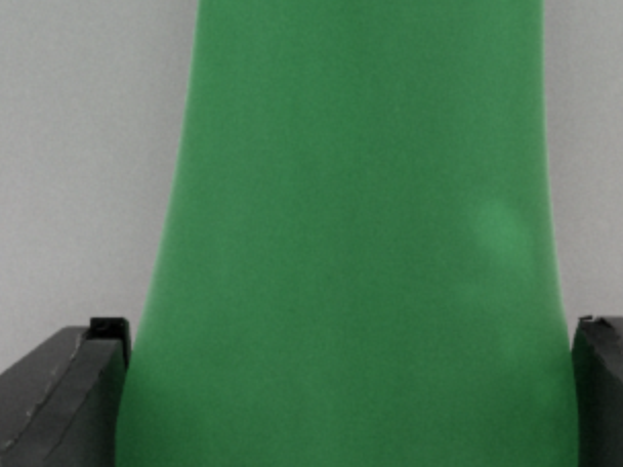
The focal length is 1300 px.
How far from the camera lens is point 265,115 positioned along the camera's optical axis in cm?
8.1

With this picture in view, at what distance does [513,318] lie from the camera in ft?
0.281

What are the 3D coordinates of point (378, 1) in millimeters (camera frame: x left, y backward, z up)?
(-4, -80, 14)

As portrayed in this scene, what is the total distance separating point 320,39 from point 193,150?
0.038 feet

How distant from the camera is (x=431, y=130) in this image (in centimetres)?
8.1

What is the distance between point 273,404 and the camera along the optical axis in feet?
0.272

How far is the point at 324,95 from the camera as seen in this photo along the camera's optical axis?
0.080 metres

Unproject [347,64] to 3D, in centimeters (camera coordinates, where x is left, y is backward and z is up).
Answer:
(-0.2, -8.0, 1.0)

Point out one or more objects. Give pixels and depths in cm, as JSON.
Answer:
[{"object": "green handled scraper", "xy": [412, 261], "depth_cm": 8.2}]

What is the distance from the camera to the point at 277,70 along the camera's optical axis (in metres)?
0.081

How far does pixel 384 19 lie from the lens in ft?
0.262

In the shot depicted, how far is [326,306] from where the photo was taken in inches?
3.23
